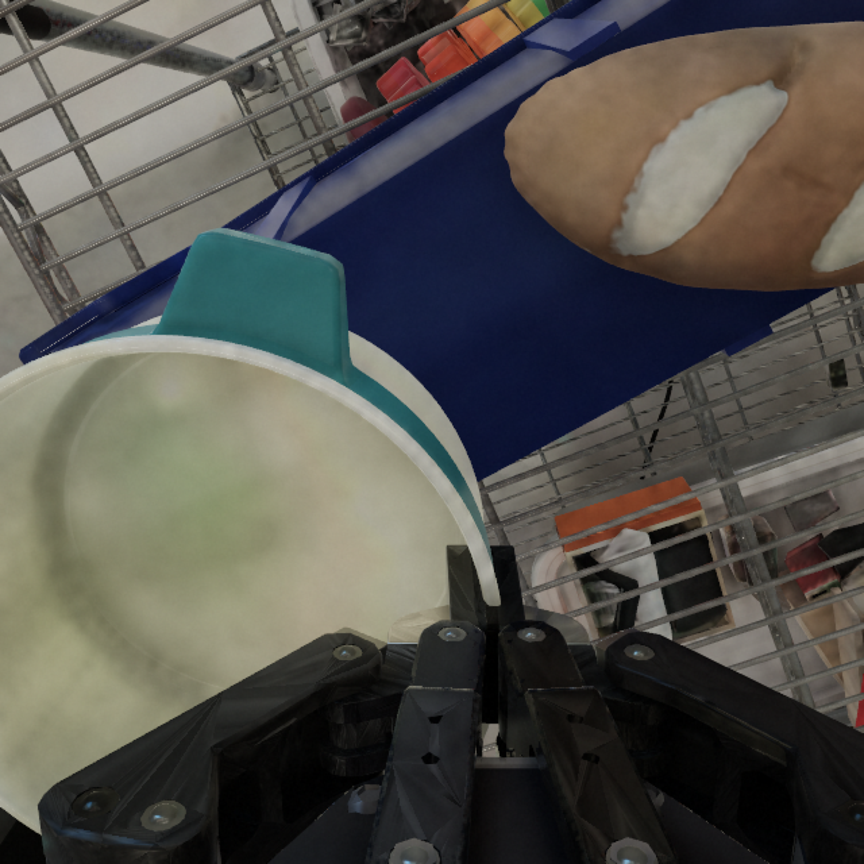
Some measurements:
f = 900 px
**Question:** How much more forward travel do the fingers need to be level with the bread loaf seen at column 681, row 186?
**Answer:** The bread loaf seen at column 681, row 186: 3.7 cm.

**Question:** Left of the end effector or right of it, where's the bread loaf seen at column 681, row 186?
**Answer:** I'd say right.

**Question:** How much up-down offset separates the bread loaf seen at column 681, row 186 from the TCP's approach line in the tool frame?
**Answer:** Go 8.6 cm up.

